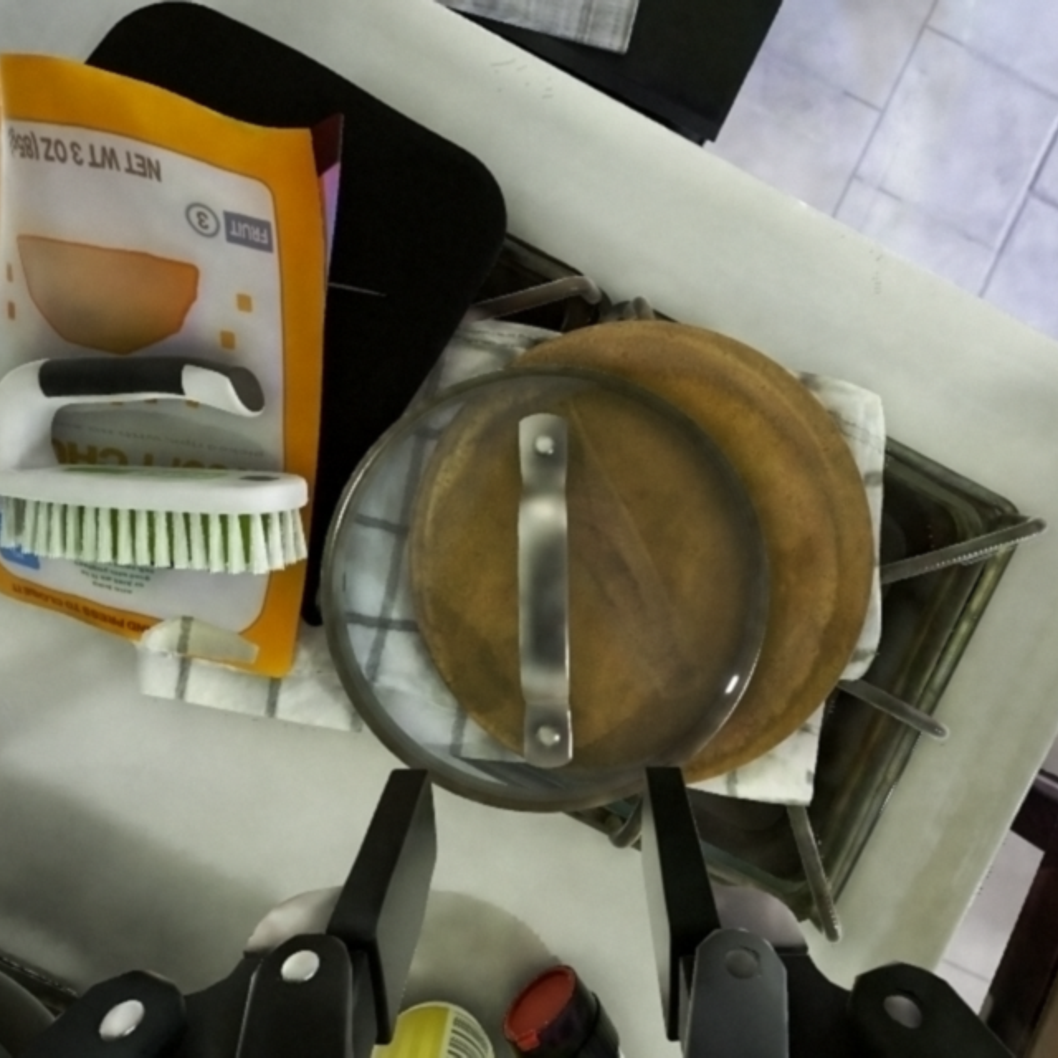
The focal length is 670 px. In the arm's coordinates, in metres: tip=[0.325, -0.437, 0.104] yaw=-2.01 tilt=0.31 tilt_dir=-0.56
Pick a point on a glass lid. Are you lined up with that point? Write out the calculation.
Glass lid: at (620, 600)
Going straight down, the gripper lands at: (544, 695)
Gap right in the picture ≈ 0.028 m
Gap up in the picture ≈ 0.028 m
Picture right, in the arm's axes = (cos(yaw), sin(yaw)) = (cos(-2.01), sin(-2.01)) = (-0.425, -0.905)
Picture up, in the arm's axes = (-sin(yaw), cos(yaw)) = (0.905, -0.425)
Move = gap right × picture right + gap up × picture up = 0.028 × (-0.425, -0.905) + 0.028 × (0.905, -0.425) = (0.013, -0.037) m
Goal = tip + move = (0.325, -0.437) + (0.013, -0.037) = (0.338, -0.474) m
Length of the move = √(0.013² + (-0.037)²) = 0.039 m
Lined up (within 0.02 m)? 0.039 ≥ 0.02, so no
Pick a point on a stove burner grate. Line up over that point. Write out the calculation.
Stove burner grate: at (1014, 536)
Going straight down, the gripper lands at: (544, 695)
Gap right in the picture ≈ 0.194 m
Gap up in the picture ≈ 0.050 m
Picture right, in the arm's axes = (cos(yaw), sin(yaw)) = (cos(-2.01), sin(-2.01)) = (-0.425, -0.905)
Picture up, in the arm's axes = (-sin(yaw), cos(yaw)) = (0.905, -0.425)
Move = gap right × picture right + gap up × picture up = 0.194 × (-0.425, -0.905) + 0.050 × (0.905, -0.425) = (-0.037, -0.197) m
Goal = tip + move = (0.325, -0.437) + (-0.037, -0.197) = (0.288, -0.634) m
Length of the move = √((-0.037)² + (-0.197)²) = 0.200 m
Lined up to begin with (within 0.02 m)? 0.200 ≥ 0.02, so no
